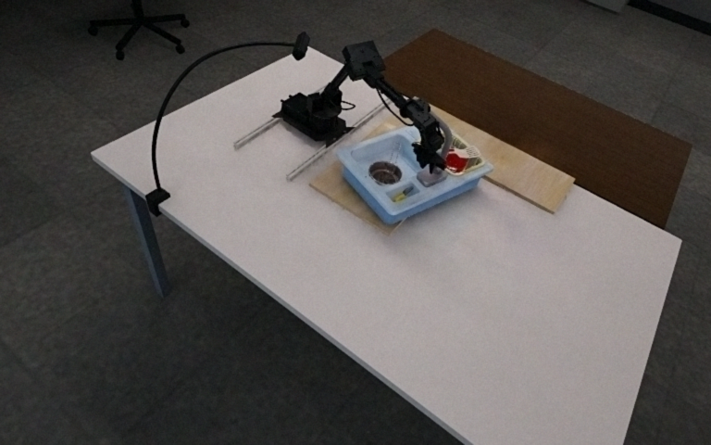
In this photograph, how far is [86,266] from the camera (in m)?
1.903

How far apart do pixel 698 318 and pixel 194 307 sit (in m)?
2.278

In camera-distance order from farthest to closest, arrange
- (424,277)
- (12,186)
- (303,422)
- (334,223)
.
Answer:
(12,186) > (303,422) > (334,223) > (424,277)

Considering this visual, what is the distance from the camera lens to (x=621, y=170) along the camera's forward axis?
1.640 meters

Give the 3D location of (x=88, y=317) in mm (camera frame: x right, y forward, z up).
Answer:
(-1018, 1759, -362)

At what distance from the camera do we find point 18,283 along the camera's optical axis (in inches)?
71.36

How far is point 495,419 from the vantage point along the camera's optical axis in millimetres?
962

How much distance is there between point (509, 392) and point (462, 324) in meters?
0.180

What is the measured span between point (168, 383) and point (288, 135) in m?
0.972

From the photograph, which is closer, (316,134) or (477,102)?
(316,134)

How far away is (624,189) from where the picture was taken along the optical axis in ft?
5.143

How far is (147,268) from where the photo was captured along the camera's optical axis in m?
1.937

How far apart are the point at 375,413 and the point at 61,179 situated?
1802 millimetres

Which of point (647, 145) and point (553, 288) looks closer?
point (553, 288)

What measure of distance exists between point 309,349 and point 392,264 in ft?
2.508

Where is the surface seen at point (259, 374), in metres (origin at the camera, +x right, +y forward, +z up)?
(-0.354, 1.705, -0.559)

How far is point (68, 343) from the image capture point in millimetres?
1683

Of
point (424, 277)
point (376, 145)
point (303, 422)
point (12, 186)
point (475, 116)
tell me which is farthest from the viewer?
point (12, 186)

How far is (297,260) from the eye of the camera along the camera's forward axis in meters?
1.161

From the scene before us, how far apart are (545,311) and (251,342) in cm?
110.4

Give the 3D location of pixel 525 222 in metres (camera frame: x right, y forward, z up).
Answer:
(0.504, 1.369, 0.001)

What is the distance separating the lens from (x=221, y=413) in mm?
1596

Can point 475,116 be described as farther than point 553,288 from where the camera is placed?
Yes
